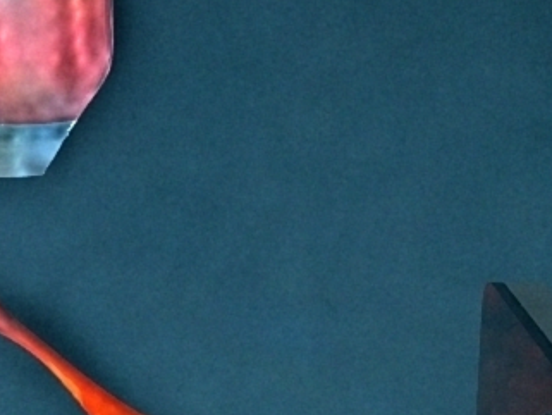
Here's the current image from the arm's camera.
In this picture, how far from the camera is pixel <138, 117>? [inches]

9.5 inches.

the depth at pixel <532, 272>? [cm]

25.0 centimetres.

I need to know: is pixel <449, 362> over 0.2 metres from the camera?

Yep.

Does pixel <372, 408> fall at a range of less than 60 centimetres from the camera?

Yep.

